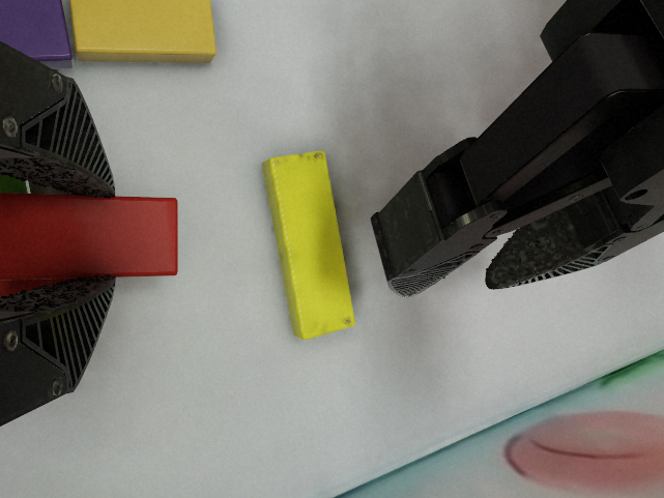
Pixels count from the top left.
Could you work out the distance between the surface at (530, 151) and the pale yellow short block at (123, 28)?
Approx. 18.1 centimetres.
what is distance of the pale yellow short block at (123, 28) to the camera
Approx. 22.6 centimetres.
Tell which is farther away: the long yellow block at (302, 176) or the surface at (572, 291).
The surface at (572, 291).
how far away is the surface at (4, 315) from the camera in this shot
Approx. 12.9 centimetres.
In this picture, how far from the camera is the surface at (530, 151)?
Approx. 14.3 centimetres.
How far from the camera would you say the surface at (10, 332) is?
Approx. 12.3 centimetres.
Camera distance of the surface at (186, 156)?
Approx. 25.2 centimetres.
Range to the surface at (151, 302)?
Approx. 24.6 centimetres.
